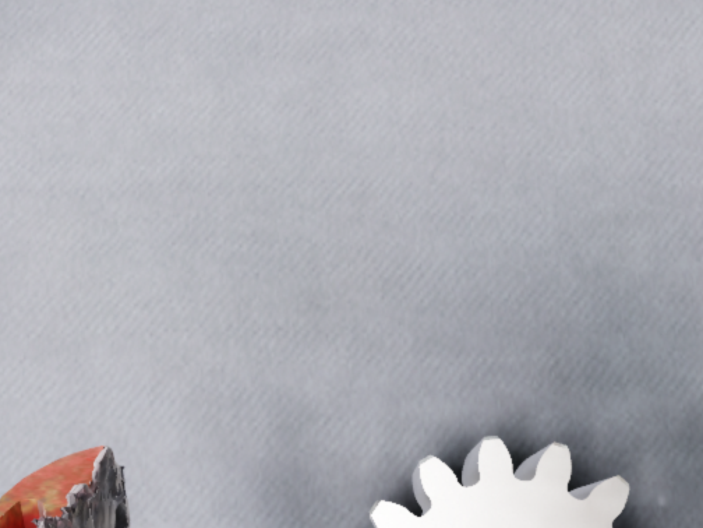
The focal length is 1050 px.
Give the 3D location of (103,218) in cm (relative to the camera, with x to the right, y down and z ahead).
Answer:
(-4.0, -0.7, 16.9)

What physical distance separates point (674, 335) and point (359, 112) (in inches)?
2.41

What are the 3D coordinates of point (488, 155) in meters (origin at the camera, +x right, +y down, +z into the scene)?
(0.022, -0.017, 0.170)

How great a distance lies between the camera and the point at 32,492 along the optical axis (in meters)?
0.090

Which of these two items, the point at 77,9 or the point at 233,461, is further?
the point at 77,9

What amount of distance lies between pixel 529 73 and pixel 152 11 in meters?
0.064

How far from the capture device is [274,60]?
175 millimetres

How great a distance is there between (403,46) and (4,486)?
9.4cm

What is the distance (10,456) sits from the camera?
0.159 m

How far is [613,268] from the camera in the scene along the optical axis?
6.48 inches

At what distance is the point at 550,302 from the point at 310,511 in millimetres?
49

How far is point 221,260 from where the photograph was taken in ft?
0.546

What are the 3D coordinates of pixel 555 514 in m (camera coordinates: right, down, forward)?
(0.025, 0.031, 0.130)

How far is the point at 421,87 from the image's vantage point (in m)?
0.174

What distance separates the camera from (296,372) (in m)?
0.161

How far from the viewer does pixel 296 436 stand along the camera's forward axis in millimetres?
159

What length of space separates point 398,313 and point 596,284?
0.031 m

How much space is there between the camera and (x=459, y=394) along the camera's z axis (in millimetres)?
160

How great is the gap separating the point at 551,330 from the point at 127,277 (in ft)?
0.220
